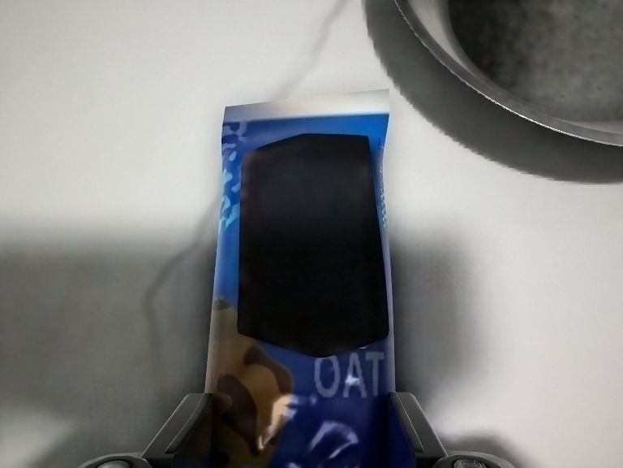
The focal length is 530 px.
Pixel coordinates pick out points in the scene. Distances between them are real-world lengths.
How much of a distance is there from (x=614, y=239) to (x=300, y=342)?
0.314ft

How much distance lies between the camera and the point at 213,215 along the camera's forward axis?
155 millimetres

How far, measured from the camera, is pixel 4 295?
14.7 centimetres

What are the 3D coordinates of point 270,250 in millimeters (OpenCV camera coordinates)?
(-10, 4, 135)

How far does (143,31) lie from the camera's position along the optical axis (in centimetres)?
17.7

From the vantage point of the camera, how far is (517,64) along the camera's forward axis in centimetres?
17.1

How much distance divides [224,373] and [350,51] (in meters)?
0.110

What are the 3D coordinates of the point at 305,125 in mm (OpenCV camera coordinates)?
(-2, -32, 155)

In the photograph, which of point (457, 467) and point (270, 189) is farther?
point (270, 189)

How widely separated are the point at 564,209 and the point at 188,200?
110mm

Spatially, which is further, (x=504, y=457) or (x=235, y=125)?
(x=235, y=125)

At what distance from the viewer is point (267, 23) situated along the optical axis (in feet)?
0.586

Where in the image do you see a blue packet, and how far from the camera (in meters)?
(324,254), 0.134 meters

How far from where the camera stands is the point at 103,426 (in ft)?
0.444

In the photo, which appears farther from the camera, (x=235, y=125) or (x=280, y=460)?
(x=235, y=125)

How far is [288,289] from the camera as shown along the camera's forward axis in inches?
5.19

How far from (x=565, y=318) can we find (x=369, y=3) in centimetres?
11.8

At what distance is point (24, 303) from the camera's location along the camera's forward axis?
146 mm
